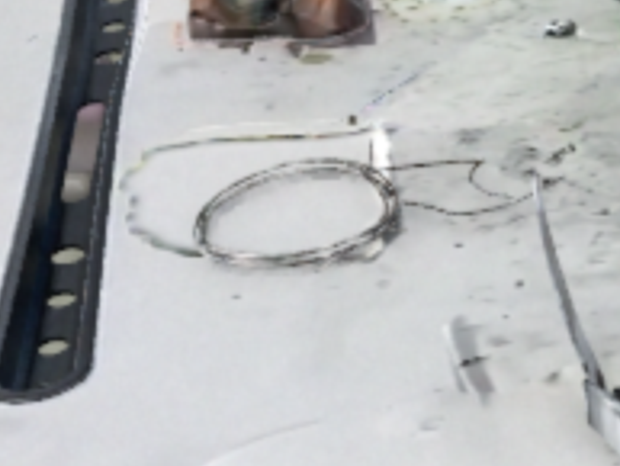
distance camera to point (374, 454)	19.5 in.
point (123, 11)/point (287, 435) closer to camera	Point (287, 435).
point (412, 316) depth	21.4 in.
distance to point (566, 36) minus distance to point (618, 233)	3.8 in.
